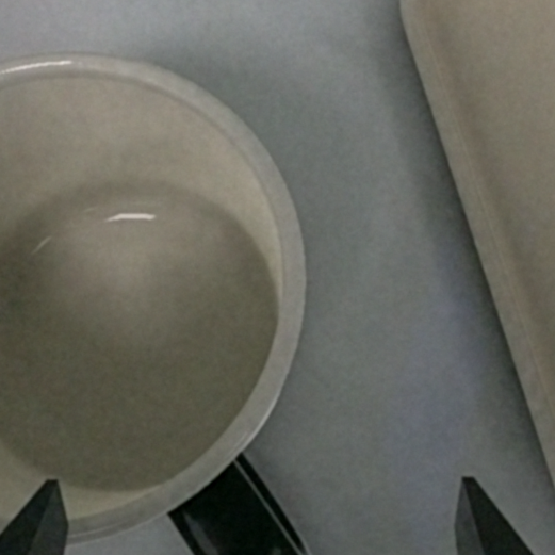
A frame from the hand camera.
How far is point (241, 3) from me, looking through this camera?
[A] 450 millimeters [B] 252 millimeters
=> B
What distance separates point (51, 456) from the camera?
[A] 217 millimeters [B] 660 millimeters [C] 379 millimeters
=> A
distance from point (241, 3) to point (245, 516)?
[A] 168 millimeters [B] 111 millimeters [C] 73 millimeters
=> A
Identify whichever of point (213, 485) and point (385, 386) lies farther from the camera.
[A] point (385, 386) [B] point (213, 485)
=> A
